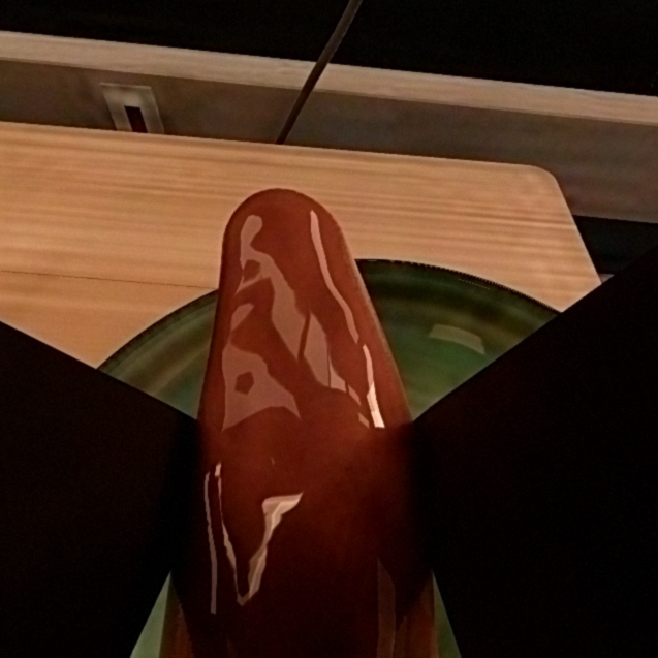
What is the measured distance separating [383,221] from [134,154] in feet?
0.579

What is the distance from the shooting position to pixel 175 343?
0.442 feet

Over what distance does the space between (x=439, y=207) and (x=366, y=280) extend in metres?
0.135

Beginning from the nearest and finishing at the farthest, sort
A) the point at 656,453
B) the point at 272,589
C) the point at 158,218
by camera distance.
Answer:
the point at 656,453 < the point at 272,589 < the point at 158,218

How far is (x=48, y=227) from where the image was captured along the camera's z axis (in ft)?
0.766

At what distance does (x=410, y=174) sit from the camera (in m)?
0.282

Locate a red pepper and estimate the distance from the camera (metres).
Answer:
[259,540], 0.051 metres

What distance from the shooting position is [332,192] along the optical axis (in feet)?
0.871

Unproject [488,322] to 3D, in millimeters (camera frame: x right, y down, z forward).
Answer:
(59, -2, 153)

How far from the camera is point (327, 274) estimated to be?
7.6cm

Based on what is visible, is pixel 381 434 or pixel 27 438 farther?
pixel 381 434

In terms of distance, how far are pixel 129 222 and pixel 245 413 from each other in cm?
22.0

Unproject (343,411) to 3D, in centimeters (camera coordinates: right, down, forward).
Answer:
(0.2, 1.2, 6.0)

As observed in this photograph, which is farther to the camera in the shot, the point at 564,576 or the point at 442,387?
the point at 442,387

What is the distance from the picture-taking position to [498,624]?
4.0cm

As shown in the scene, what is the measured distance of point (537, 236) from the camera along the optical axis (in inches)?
9.81

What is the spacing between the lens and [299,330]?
0.066 meters

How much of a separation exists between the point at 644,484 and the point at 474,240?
0.789ft
